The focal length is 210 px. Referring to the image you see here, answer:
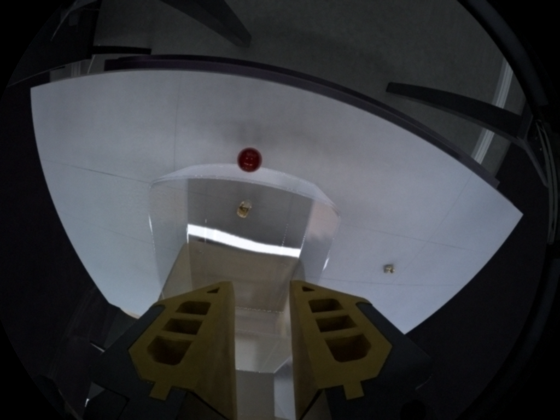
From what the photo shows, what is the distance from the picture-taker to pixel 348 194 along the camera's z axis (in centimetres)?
18.2

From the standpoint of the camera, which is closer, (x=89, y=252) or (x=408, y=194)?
(x=408, y=194)

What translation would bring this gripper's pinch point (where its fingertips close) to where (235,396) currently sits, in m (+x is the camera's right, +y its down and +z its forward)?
(-0.009, 0.039, -0.032)

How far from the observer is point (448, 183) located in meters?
0.170

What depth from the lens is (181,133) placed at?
0.487 feet

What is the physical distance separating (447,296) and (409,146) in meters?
0.397

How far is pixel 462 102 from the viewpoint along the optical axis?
27.3 cm

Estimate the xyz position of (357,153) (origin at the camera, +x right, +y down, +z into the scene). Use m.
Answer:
(0.064, -0.047, 0.158)

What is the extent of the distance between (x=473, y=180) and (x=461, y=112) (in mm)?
252

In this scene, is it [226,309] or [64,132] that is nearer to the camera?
[226,309]

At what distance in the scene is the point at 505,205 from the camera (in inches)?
7.22

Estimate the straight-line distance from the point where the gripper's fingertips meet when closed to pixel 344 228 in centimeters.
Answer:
13.8

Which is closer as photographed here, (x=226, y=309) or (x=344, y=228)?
(x=226, y=309)

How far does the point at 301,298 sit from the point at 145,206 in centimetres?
19.9

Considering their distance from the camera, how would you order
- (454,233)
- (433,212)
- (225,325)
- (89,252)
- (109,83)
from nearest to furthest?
(225,325) → (109,83) → (433,212) → (454,233) → (89,252)

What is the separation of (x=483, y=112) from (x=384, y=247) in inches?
13.54

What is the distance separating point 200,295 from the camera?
0.068 m

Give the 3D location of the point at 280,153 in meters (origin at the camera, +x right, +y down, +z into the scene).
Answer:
(0.001, -0.045, 0.160)

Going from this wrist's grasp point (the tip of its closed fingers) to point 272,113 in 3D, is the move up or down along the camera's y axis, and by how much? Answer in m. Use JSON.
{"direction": "up", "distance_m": 0.107}

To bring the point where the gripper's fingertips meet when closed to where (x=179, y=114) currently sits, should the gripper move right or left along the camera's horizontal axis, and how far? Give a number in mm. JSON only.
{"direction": "left", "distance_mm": 72}

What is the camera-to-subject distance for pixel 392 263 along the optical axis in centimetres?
24.1

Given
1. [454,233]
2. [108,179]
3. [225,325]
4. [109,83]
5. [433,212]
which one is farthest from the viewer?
[454,233]

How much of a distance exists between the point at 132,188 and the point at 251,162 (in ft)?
0.478

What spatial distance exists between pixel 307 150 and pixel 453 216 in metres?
0.207

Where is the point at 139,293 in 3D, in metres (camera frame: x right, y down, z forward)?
(-0.267, 0.158, 0.307)

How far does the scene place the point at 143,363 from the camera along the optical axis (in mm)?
30

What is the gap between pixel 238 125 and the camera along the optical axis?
14.7 cm
